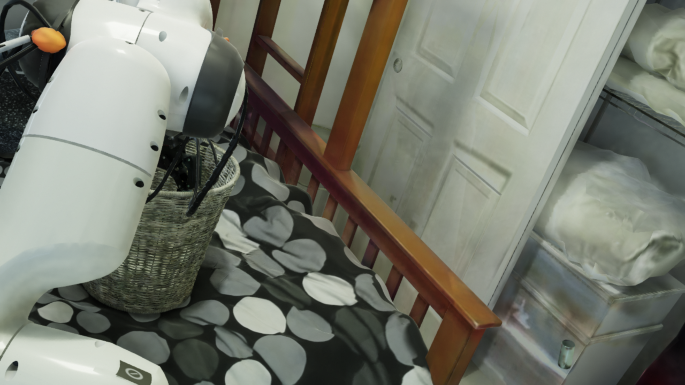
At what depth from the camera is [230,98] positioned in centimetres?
67.0

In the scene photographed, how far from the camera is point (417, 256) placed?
1.403 metres

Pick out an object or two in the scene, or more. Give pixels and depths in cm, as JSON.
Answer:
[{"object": "wicker basket", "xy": [207, 225], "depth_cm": 118.5}]

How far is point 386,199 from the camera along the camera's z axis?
9.276 ft

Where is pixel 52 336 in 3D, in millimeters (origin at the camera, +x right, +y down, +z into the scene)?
(-225, 111, 530)

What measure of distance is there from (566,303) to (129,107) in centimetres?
207.6

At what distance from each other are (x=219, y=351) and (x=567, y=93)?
137.0 centimetres

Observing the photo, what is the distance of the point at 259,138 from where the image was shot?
219.9cm

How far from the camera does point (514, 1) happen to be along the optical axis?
7.345 ft

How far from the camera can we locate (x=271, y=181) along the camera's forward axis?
1.620m

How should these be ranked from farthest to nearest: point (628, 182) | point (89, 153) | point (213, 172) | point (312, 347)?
point (628, 182), point (312, 347), point (213, 172), point (89, 153)

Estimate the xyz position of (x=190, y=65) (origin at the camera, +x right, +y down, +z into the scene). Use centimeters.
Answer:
(-14.5, -12.1, 65.1)

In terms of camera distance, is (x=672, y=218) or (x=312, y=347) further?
(x=672, y=218)

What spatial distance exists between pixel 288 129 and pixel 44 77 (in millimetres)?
1263

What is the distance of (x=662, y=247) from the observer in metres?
2.132

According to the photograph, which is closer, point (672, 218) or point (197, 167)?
point (197, 167)

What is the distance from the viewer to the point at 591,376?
8.103 ft

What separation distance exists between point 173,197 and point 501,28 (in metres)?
1.546
